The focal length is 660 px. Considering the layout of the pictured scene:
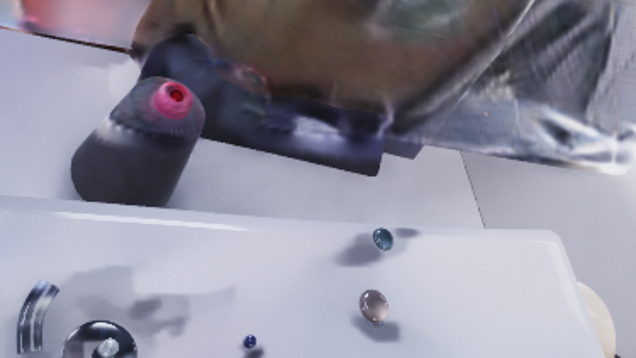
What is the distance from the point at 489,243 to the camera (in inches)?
14.98

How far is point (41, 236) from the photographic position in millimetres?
255

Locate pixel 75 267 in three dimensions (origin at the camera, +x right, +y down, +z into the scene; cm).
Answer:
(-9.0, 3.3, 25.6)

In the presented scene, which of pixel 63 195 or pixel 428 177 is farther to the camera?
pixel 428 177

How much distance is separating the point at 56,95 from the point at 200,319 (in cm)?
34.4

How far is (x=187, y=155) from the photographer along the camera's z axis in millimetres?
481

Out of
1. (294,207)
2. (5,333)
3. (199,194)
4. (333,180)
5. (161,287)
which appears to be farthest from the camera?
(333,180)

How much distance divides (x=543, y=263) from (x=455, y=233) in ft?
0.226

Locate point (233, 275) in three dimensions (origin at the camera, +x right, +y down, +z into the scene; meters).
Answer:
(-0.036, 0.041, 0.287)

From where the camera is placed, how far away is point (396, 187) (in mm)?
701

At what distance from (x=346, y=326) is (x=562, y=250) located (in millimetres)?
182

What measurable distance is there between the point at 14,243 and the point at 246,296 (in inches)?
3.58

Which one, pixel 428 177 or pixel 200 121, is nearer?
pixel 200 121

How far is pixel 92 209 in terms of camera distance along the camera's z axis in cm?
27.2

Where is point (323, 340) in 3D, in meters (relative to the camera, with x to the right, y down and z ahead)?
(0.003, 0.071, 0.293)

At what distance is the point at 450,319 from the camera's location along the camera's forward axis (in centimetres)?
33.7

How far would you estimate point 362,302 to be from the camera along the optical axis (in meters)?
0.310

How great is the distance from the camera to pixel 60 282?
9.87 inches

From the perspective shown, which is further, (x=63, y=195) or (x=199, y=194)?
(x=199, y=194)

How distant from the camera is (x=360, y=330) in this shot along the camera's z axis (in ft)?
1.003

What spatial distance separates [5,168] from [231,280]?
0.289m

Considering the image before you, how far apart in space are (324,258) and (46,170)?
289 mm

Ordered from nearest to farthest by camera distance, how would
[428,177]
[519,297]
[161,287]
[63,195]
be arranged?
[161,287] → [519,297] → [63,195] → [428,177]
